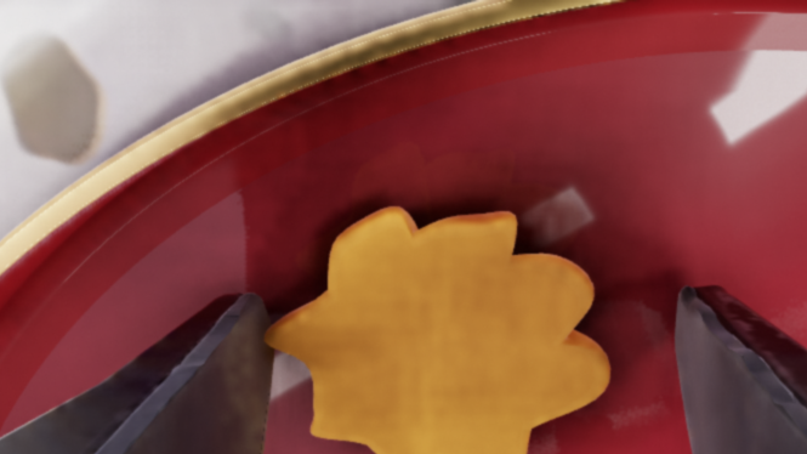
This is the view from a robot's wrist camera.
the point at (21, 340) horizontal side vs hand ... left
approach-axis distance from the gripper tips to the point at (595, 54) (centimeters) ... 2.3
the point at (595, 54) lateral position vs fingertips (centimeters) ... 1.8 to the right
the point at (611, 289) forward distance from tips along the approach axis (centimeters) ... 0.7
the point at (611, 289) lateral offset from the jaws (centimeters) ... 2.2 to the right
